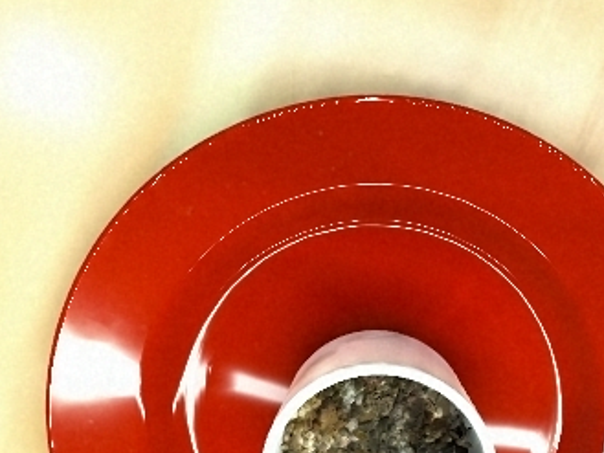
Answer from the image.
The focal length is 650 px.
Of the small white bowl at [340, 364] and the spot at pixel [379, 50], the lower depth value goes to the small white bowl at [340, 364].
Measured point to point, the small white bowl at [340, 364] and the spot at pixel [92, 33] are 16 cm apart.
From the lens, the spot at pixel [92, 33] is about 27 cm away.
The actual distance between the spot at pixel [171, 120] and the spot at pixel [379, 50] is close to 9 cm.
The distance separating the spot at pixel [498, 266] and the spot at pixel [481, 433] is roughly 8 cm.
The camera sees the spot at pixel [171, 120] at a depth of 27 cm.
